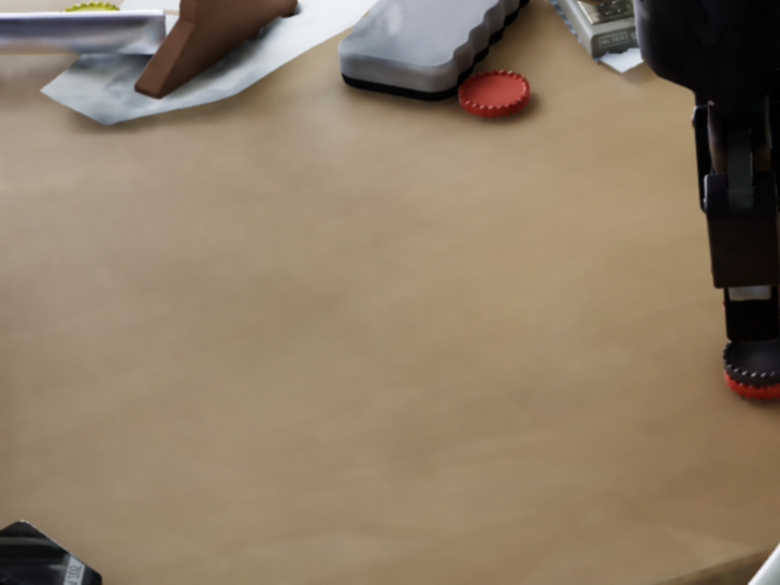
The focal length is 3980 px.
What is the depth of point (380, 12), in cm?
184.6
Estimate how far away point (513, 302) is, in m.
1.683
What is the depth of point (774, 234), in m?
1.511
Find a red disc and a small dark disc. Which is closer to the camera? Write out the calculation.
Red disc: pixel (503, 92), depth ≈ 181.0 cm
Small dark disc: pixel (774, 366), depth ≈ 161.8 cm
Comparison: 161.8 < 181.0
Closer to the camera: small dark disc
